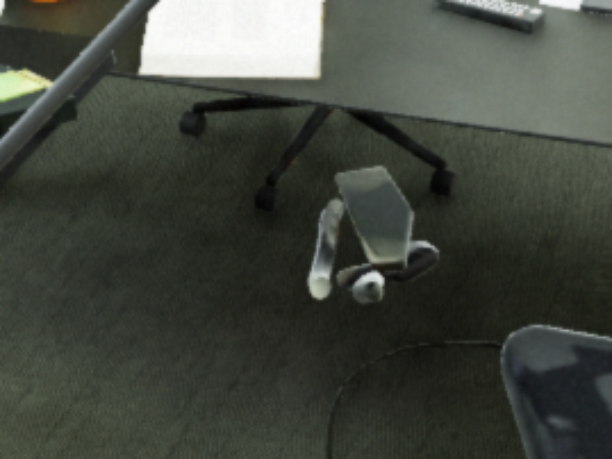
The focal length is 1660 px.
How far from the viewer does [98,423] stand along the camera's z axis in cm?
280.4

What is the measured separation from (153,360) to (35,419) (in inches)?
9.99

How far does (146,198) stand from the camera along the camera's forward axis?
11.281 feet

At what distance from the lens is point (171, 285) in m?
3.164

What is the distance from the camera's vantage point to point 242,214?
338.6 cm

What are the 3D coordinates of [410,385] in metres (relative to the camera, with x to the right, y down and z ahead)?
(0.182, 0.271, 2.902)

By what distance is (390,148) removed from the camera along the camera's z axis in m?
3.624

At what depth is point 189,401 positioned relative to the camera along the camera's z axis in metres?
2.859

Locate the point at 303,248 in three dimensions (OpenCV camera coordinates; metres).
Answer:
(-0.005, 0.038, 3.277)

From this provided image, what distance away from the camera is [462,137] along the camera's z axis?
3.670 meters

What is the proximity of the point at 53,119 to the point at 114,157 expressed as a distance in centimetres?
165.2

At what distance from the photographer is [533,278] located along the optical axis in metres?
3.191

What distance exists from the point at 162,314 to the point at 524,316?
67.0cm

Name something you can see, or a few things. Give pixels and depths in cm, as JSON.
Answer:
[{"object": "black remote", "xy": [469, 3], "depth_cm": 245.7}]

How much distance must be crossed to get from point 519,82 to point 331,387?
81.7 centimetres
